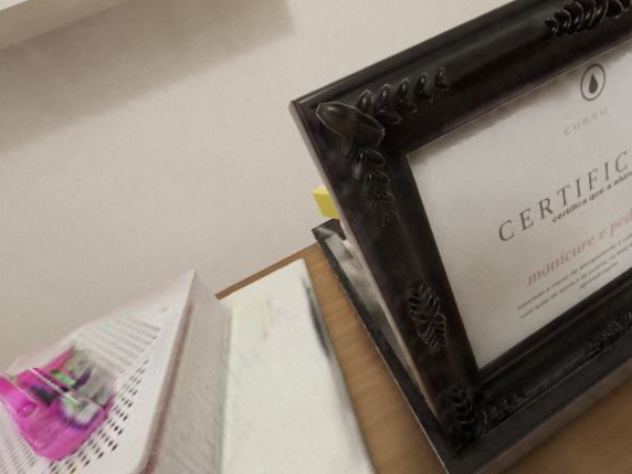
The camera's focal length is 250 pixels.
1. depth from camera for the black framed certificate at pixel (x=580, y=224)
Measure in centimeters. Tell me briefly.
The camera sees the black framed certificate at pixel (x=580, y=224) at a depth of 12.7cm.
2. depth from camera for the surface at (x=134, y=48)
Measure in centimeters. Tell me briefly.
The camera sees the surface at (x=134, y=48) at a depth of 62.3cm.
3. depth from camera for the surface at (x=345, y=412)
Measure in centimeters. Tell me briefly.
The camera sees the surface at (x=345, y=412) at a depth of 20.0cm.
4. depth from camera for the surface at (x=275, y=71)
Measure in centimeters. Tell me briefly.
The camera sees the surface at (x=275, y=71) at a depth of 69.6cm.
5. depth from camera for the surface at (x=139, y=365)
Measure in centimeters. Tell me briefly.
The camera sees the surface at (x=139, y=365) at a depth of 22.5cm.
